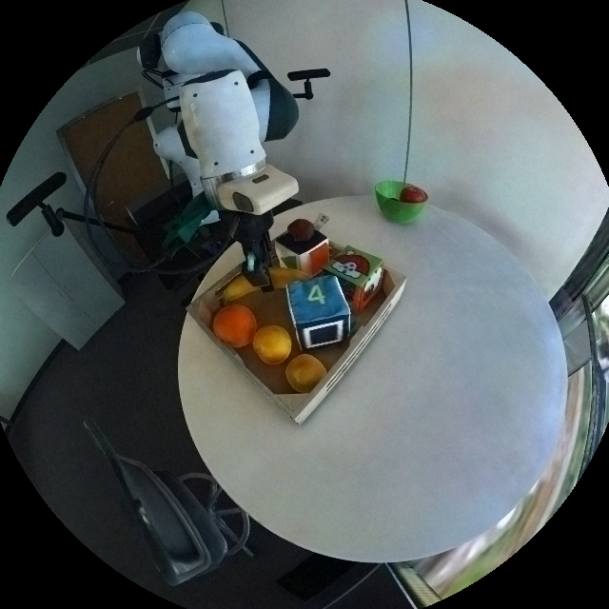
Question: Figure out whether the colorful block near column 362, row 282 or the spot at pixel column 429, row 302 is nearer the camera.
Answer: The colorful block near column 362, row 282.

Question: Could you estimate how far the chair near column 147, row 492 is from the camera? I need it in centimetres.
Answer: 35.5 centimetres.

Question: How far apart, point to point, are the yellow orange fruit near column 268, row 345 and the spot at pixel column 328, row 543? I need it in centimetres.
Answer: 30.4 centimetres.

